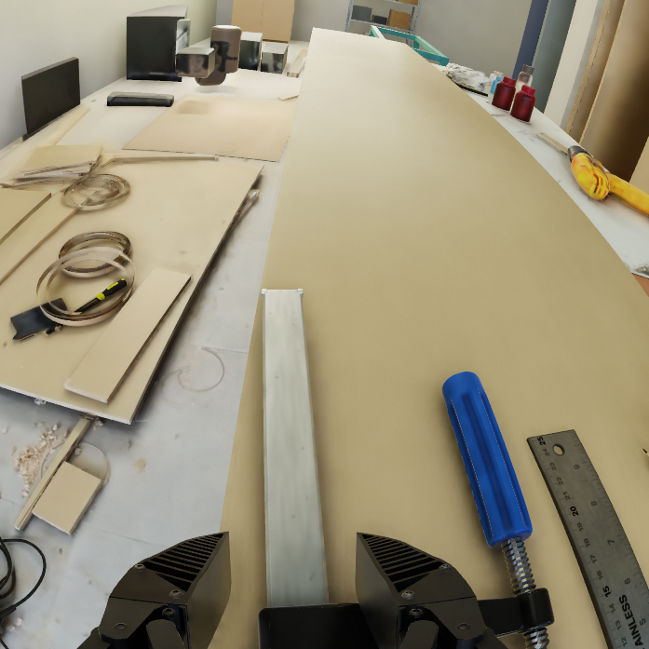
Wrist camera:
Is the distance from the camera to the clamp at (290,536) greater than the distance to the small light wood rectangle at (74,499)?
No.
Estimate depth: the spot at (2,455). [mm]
That's 935 mm.
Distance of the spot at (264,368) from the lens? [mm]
Close to 239 mm.
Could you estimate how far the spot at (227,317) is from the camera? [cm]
Around 144.7 cm.
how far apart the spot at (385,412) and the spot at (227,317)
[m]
Looks like 1.251 m.
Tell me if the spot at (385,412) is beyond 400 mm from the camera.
No.
